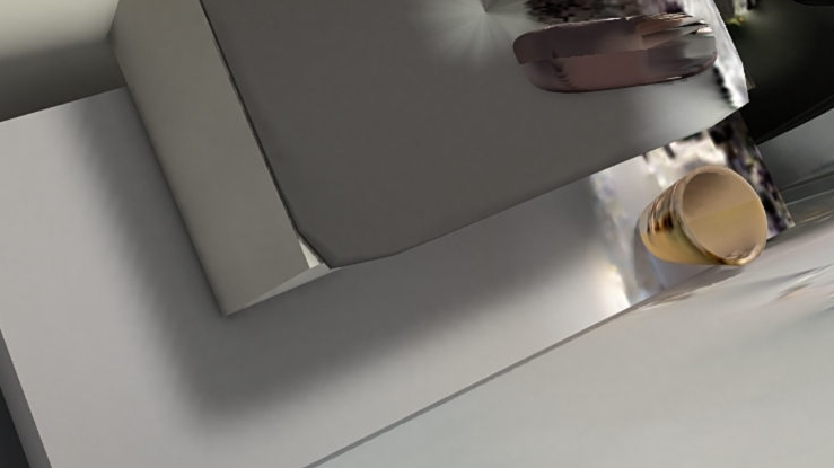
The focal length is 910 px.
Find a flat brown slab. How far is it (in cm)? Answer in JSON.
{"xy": [553, 60], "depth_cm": 72.7}
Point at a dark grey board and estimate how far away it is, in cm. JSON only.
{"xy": [366, 51], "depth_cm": 68.5}
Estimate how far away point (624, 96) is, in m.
0.752
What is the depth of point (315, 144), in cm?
65.2
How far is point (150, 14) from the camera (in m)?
0.757
